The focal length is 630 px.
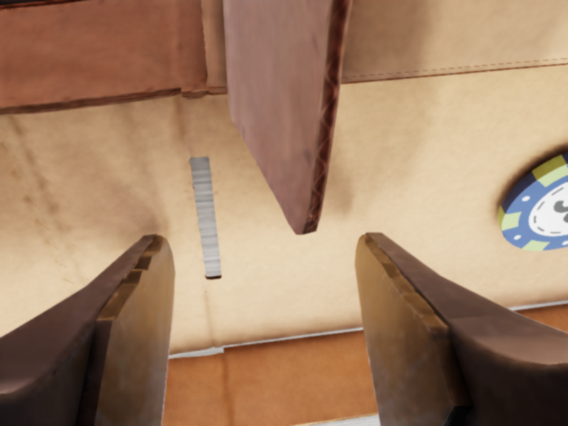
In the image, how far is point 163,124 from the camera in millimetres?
125

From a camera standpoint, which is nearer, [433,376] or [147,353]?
[433,376]

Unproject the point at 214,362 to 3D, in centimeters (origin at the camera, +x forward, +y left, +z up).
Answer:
(20.0, 2.2, -4.8)

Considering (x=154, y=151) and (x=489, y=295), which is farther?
(x=489, y=295)

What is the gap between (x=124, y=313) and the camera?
0.331 ft

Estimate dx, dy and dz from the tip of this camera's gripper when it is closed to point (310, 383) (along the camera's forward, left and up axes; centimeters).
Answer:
(5.1, -1.4, -5.0)

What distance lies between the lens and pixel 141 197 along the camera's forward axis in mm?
141

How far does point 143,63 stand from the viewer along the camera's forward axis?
0.289 ft

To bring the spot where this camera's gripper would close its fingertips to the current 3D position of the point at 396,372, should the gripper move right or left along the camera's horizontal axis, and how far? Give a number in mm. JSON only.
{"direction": "right", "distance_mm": 26}

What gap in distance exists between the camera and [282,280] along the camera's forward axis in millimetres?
179

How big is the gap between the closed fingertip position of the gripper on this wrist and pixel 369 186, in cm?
2.9

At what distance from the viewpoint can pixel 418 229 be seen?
0.559 ft

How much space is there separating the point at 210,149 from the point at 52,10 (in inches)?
1.76

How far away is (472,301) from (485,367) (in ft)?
0.08

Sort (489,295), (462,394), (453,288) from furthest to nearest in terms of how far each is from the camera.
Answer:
(489,295)
(453,288)
(462,394)

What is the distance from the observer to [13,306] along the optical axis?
0.515 feet

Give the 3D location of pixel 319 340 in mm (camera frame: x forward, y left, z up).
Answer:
(207, -12, -42)

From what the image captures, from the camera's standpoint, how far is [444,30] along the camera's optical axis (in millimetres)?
82

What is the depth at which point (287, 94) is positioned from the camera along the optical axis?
0.05 metres

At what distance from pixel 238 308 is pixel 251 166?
61 mm

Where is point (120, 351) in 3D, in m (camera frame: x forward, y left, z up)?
(0.099, 0.026, -0.022)

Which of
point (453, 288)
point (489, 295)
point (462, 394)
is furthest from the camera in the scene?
point (489, 295)

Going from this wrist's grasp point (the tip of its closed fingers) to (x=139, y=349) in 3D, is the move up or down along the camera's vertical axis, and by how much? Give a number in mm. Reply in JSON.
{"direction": "down", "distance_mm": 21}

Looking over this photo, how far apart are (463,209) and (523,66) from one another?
8.0cm

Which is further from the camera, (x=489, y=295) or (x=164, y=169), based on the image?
(x=489, y=295)

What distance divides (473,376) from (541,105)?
0.270ft
